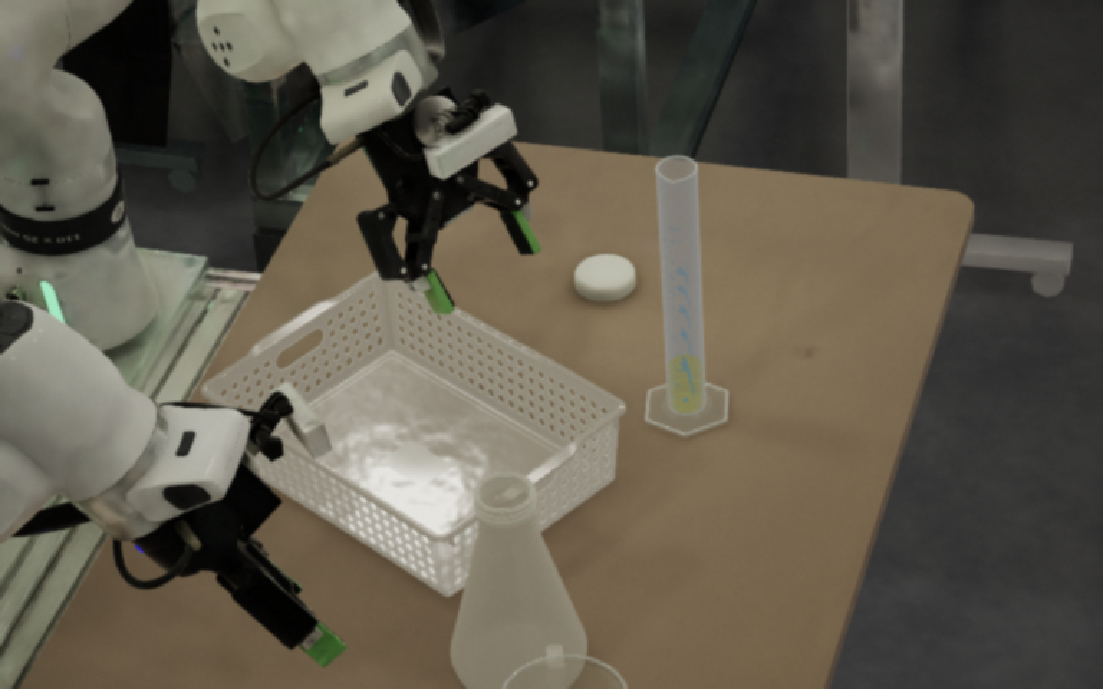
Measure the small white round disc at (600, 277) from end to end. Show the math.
Real size: about 5.2 cm
Opposite edges: (574, 277), (634, 277)
Apparent size = 634 - 574 = 60 px
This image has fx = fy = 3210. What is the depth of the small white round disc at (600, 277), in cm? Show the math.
Depth = focal length * real size / apparent size = 3210 * 5.2 / 60 = 278.2 cm
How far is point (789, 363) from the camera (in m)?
2.699
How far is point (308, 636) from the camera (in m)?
2.204
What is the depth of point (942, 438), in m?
4.012
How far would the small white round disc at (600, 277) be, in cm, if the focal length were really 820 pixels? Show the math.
Depth = focal length * real size / apparent size = 820 * 5.2 / 60 = 71.1 cm
